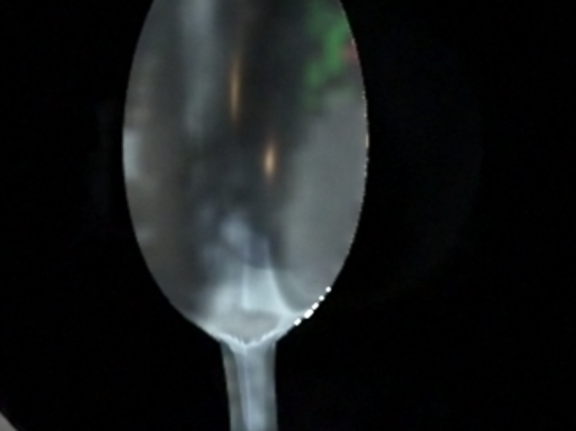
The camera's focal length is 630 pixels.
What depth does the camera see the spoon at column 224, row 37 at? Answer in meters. Estimated at 0.082 m.
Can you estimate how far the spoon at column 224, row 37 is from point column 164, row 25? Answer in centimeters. I get 0.9 cm.
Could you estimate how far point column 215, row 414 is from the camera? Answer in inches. Somewhere near 6.9 in.
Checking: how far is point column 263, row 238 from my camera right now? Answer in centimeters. Approximately 8.5 cm.
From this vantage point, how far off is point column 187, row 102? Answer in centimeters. 8.2 cm from the camera.
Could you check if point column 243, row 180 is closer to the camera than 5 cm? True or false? false
